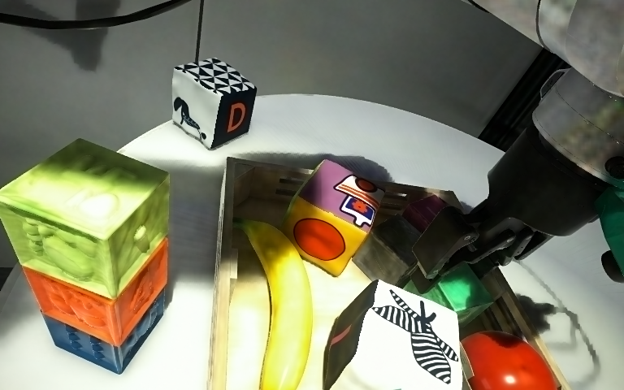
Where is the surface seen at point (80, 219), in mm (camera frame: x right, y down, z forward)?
(-106, 11, 162)

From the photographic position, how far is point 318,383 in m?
0.293

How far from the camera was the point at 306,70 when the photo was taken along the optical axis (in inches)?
38.94

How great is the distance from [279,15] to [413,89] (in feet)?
1.541

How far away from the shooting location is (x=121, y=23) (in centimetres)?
20.5

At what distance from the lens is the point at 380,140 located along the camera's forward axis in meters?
0.627

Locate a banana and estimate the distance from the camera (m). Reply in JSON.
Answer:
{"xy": [283, 279], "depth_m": 0.314}

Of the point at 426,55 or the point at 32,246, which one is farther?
the point at 426,55

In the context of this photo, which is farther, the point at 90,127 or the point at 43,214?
the point at 90,127

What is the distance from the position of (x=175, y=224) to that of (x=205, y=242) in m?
0.038

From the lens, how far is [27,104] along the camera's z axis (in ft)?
2.991

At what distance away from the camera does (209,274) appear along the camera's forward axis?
0.340m

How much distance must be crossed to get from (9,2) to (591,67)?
1036 mm

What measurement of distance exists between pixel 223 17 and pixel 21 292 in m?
0.764

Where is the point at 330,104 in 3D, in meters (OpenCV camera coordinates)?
(0.035, -0.172, 0.672)

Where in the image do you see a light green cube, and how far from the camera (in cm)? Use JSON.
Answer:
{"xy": [108, 235], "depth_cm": 15.8}

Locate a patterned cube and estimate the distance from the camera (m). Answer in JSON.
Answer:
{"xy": [210, 115], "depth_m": 0.442}

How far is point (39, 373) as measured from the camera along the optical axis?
247 millimetres

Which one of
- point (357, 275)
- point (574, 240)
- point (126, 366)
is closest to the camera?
point (126, 366)

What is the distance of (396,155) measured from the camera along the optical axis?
0.606 m
